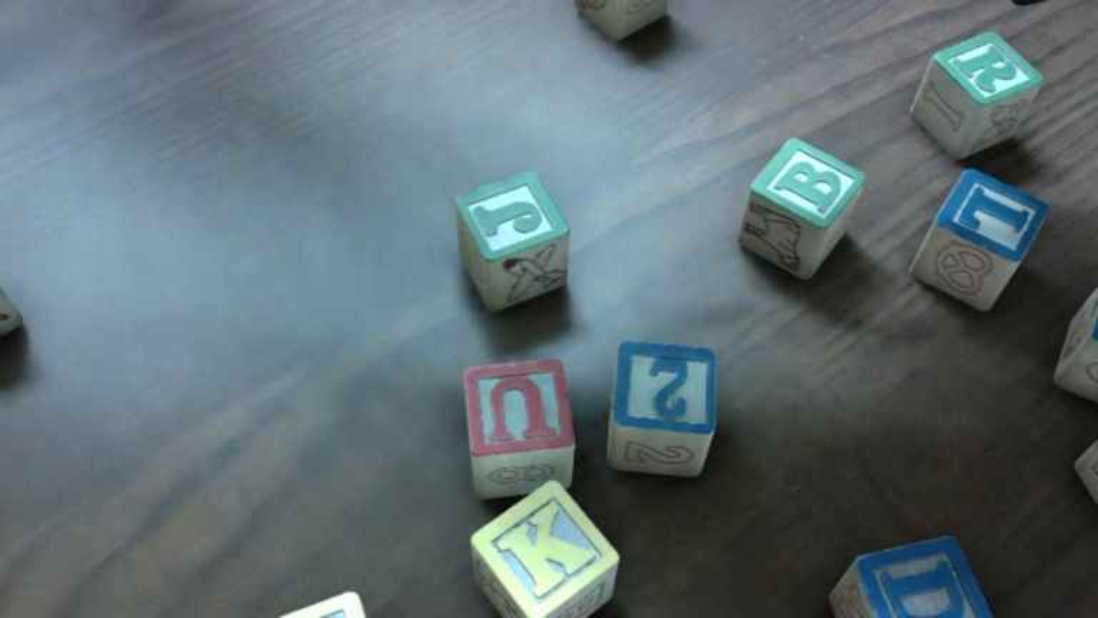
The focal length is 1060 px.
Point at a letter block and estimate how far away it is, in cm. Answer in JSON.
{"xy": [807, 222], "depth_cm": 35.4}
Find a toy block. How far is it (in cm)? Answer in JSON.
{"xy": [665, 375], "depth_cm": 32.0}
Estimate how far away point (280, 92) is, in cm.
42.3
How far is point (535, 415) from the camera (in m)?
0.310
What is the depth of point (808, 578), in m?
0.316
